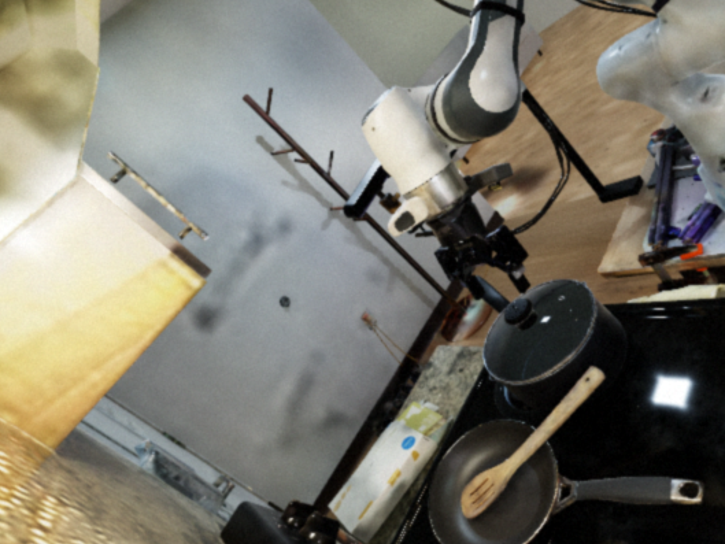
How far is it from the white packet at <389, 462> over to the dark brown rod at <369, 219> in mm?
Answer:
Around 1790 millimeters.
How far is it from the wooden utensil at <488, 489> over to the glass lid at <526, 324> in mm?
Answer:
Around 257 millimeters.
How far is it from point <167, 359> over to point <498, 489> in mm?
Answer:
Around 1988 millimeters.
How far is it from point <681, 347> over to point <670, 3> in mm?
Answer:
Around 518 millimeters.
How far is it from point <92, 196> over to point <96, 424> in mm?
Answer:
Around 933 millimeters.
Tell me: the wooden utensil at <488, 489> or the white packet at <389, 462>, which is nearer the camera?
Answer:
The wooden utensil.
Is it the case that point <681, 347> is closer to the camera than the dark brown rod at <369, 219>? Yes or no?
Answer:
Yes.
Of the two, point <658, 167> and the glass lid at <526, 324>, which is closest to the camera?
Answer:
The glass lid at <526, 324>.
